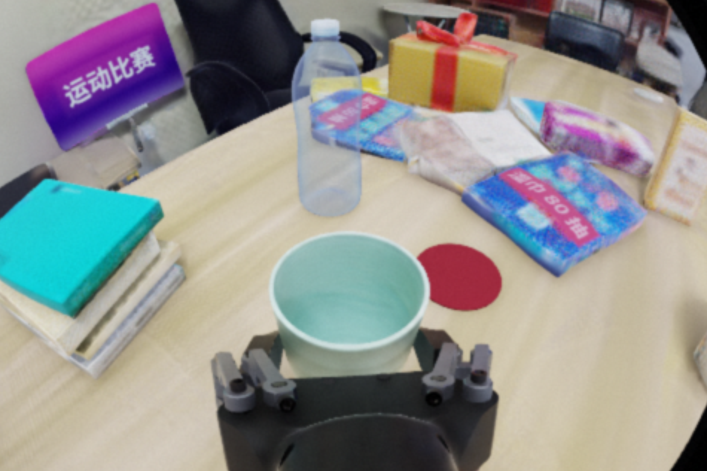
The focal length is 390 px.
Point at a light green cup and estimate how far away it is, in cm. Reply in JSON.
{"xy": [368, 295], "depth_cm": 24.8}
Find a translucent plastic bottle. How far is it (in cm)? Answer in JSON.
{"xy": [338, 124], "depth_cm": 37.5}
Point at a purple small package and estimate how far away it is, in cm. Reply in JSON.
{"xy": [606, 145], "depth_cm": 52.5}
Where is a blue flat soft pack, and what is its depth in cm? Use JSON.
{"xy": [573, 224], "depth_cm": 38.6}
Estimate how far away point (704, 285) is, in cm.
33.4
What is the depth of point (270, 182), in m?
0.51
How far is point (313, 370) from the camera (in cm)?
18.9
